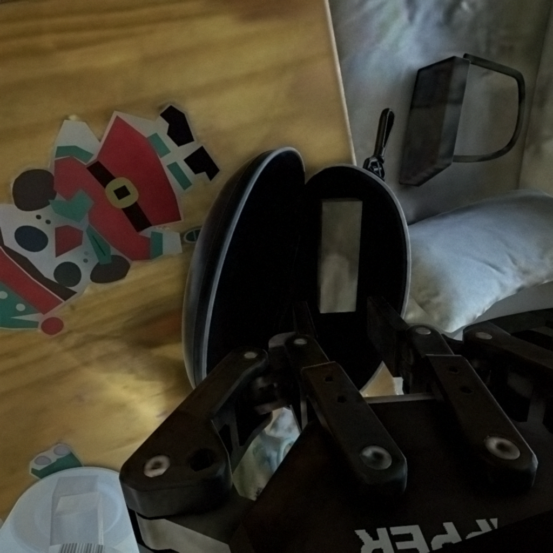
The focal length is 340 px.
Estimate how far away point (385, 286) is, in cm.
22.6
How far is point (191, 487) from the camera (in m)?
0.070
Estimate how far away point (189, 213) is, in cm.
20.9
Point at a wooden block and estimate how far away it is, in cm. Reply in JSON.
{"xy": [336, 297], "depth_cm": 22.9}
